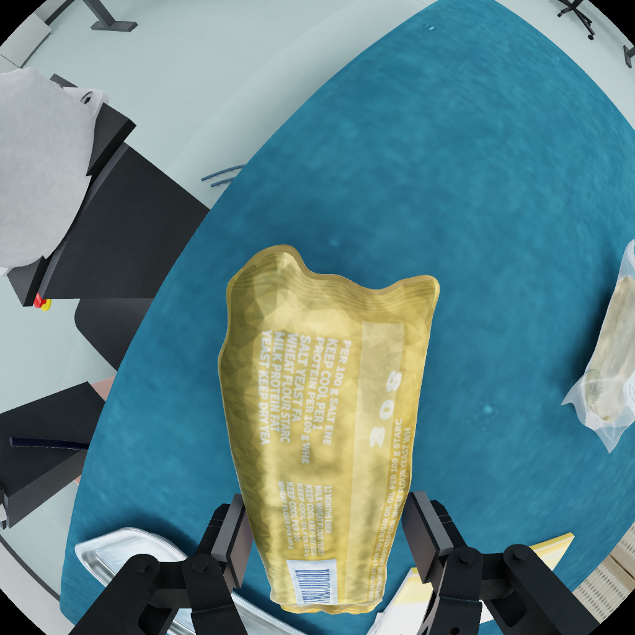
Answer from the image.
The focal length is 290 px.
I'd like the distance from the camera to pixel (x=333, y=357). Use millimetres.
Looks like 79 mm.
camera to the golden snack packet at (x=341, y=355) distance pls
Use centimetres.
Its depth is about 7.9 cm.
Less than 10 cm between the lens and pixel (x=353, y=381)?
Yes
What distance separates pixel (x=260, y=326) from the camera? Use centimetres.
The depth is 7.9 cm.
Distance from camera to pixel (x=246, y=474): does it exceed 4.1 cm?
Yes
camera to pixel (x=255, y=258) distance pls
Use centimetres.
About 8.3 cm from the camera.
